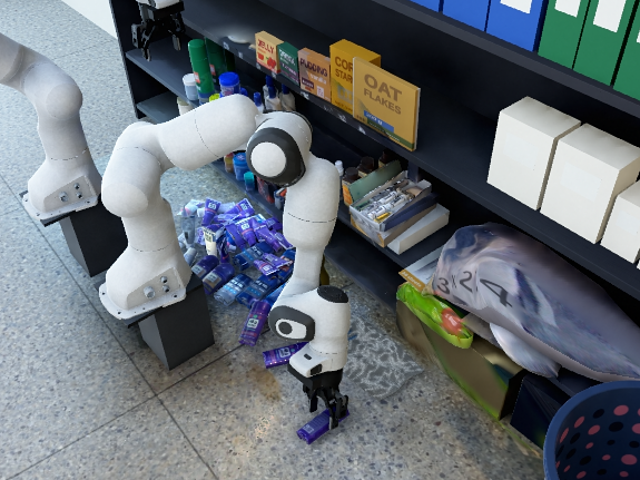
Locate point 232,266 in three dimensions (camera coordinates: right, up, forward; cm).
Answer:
(-25.7, -7.8, 204.6)

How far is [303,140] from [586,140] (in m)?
0.52

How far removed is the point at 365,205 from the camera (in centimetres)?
175.5

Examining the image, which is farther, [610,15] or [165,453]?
[165,453]

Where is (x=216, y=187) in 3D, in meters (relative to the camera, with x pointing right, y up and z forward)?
(-0.354, 0.179, 2.398)

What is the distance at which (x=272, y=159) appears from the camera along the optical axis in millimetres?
1303

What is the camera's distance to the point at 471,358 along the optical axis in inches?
64.39

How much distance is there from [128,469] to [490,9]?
124.2 cm

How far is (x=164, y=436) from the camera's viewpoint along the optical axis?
166.3 centimetres

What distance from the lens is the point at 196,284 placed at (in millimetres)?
1686

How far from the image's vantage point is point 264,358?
180.2 centimetres

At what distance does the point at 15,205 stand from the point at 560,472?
6.300ft

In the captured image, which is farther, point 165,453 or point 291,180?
point 165,453

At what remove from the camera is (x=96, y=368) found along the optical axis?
182.5 cm

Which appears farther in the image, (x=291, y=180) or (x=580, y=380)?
(x=580, y=380)

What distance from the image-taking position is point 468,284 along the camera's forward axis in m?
1.55

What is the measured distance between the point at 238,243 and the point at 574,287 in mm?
1011
